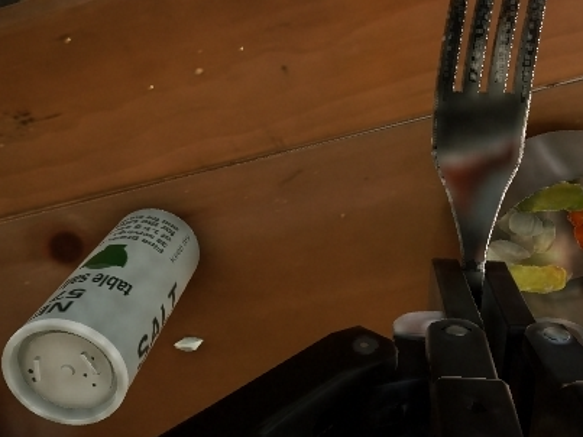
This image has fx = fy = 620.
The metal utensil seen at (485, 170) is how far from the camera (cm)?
About 15.0 cm.
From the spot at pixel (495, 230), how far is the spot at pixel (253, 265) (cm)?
Somewhere around 11.3 cm.
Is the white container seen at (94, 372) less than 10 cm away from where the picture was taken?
no
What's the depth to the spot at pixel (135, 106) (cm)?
The camera is 27.4 cm from the spot at pixel (135, 106).
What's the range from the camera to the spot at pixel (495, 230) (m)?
Roughly 0.269 m from the viewpoint.
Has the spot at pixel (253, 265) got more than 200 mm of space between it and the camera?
yes
